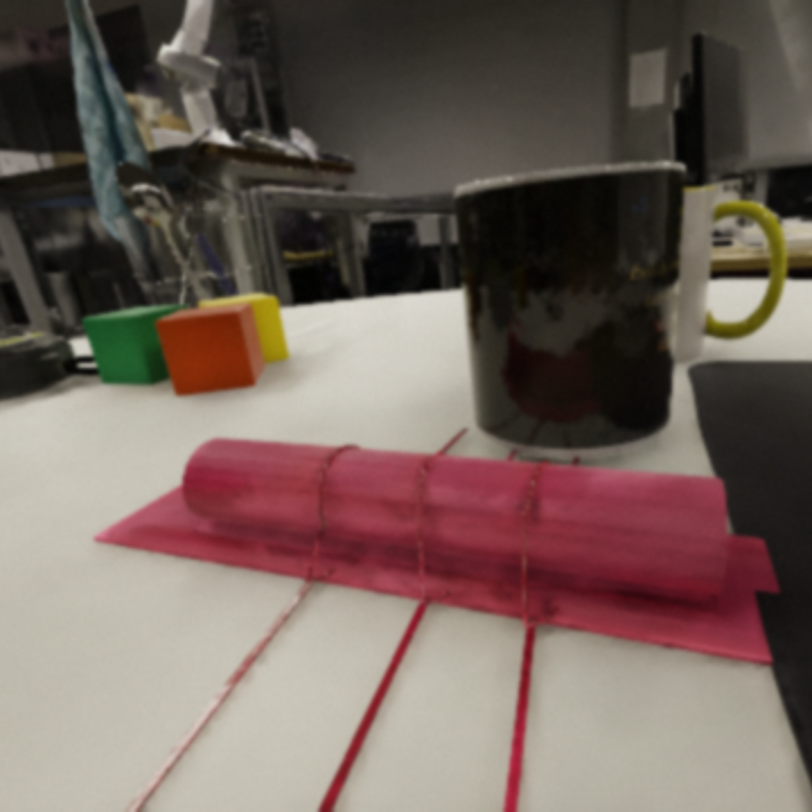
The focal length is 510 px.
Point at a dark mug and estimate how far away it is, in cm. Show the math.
Location: (603, 242)
Edge pixels: (568, 169), (589, 457)
Apparent size = √((589 - 568)² + (457 - 169)²) = 289 px
True size ≈ 10.0 cm
Distance from the camera = focal length × true size / apparent size = 510 × 10.0 / 289 = 17.6 cm
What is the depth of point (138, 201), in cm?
37.4
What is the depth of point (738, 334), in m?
0.30
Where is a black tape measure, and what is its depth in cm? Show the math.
Location: (50, 359)
Edge pixels: (12, 338), (22, 396)
Apparent size = √((22 - 12)² + (396 - 338)²) = 59 px
True size ≈ 4.2 cm
Distance from the camera = focal length × true size / apparent size = 510 × 4.2 / 59 = 36.3 cm
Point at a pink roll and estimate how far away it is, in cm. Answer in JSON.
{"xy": [576, 531], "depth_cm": 11.7}
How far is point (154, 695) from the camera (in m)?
0.11
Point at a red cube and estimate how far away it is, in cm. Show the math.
Location: (208, 366)
Edge pixels: (205, 307), (216, 390)
Apparent size = √((216 - 205)² + (390 - 307)²) = 84 px
True size ≈ 5.4 cm
Distance from the camera = focal length × true size / apparent size = 510 × 5.4 / 84 = 32.8 cm
